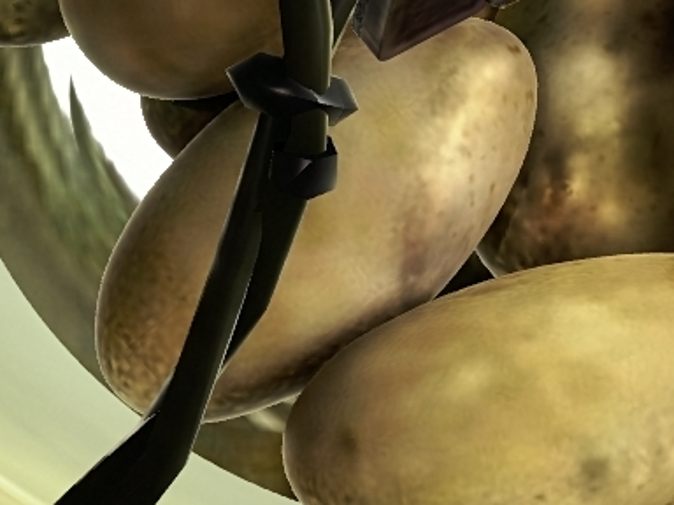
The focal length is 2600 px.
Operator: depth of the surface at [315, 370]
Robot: 43.4 cm
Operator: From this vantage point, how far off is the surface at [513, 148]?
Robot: 44.0 cm
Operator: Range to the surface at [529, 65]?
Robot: 44.6 cm
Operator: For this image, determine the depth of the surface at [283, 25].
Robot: 24.8 cm
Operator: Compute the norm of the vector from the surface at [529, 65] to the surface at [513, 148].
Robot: 1.6 cm
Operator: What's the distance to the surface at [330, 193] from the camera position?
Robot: 42.4 cm
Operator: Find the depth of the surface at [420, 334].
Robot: 41.8 cm
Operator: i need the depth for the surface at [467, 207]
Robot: 43.4 cm
